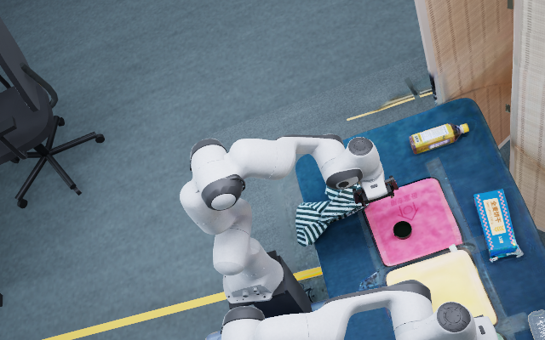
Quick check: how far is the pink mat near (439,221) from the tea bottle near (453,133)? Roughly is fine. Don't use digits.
thirty-three centimetres

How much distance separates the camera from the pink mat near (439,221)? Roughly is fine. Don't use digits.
two hundred twenty-five centimetres

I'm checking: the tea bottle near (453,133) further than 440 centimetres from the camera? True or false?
false

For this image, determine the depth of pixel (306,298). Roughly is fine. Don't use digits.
two hundred sixty-three centimetres

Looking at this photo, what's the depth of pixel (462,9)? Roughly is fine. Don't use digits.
two hundred twenty-five centimetres

